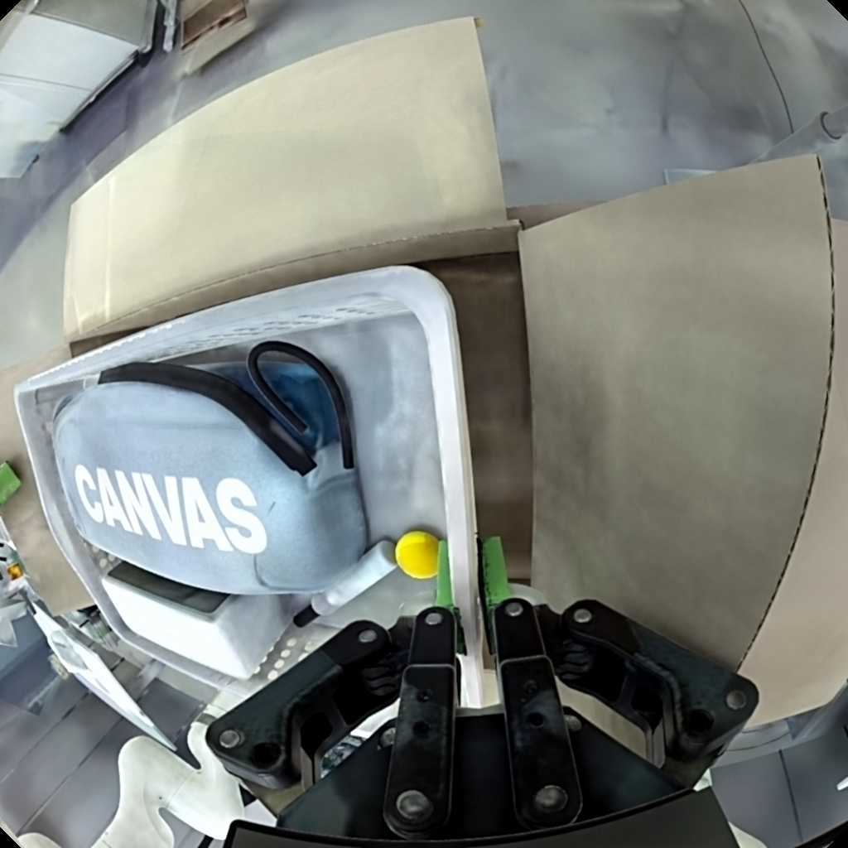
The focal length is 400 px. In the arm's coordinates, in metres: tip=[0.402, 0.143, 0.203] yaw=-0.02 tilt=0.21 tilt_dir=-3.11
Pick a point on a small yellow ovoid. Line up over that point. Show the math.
Small yellow ovoid: pixel (423, 550)
Spot straight below the gripper: (500, 440)
Error right in the picture ≈ -0.026 m
Error up in the picture ≈ -0.014 m
Picture right, in the arm's axes = (cos(yaw), sin(yaw)) = (cos(-0.02), sin(-0.02)) = (1.000, -0.020)
Picture up, in the arm's axes = (-sin(yaw), cos(yaw)) = (0.020, 1.000)
Move = error right × picture right + error up × picture up = -0.026 × (1.000, -0.020) + (-0.014) × (0.020, 1.000) = (-0.026, -0.013) m
New position = tip + move = (0.402, 0.143) + (-0.026, -0.013) = (0.376, 0.130) m
Distance to move = √((-0.026)² + (-0.013)²) = 0.029 m
Already lined up (within 0.02 m)? 0.029 ≥ 0.02, so no
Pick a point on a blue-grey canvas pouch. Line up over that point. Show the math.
Blue-grey canvas pouch: pixel (244, 486)
Spot straight below the gripper: (500, 440)
Error right in the picture ≈ -0.093 m
Error up in the picture ≈ 0.031 m (measured in the arm's xy plane; from this camera angle, the point appears below the landing spot)
Picture right, in the arm's axes = (cos(yaw), sin(yaw)) = (cos(-0.02), sin(-0.02)) = (1.000, -0.020)
Picture up, in the arm's axes = (-sin(yaw), cos(yaw)) = (0.020, 1.000)
Move = error right × picture right + error up × picture up = -0.093 × (1.000, -0.020) + 0.031 × (0.020, 1.000) = (-0.092, 0.033) m
New position = tip + move = (0.402, 0.143) + (-0.092, 0.033) = (0.310, 0.176) m
Distance to move = √((-0.092)² + 0.033²) = 0.098 m
Already lined up (within 0.02 m)? 0.098 ≥ 0.02, so no
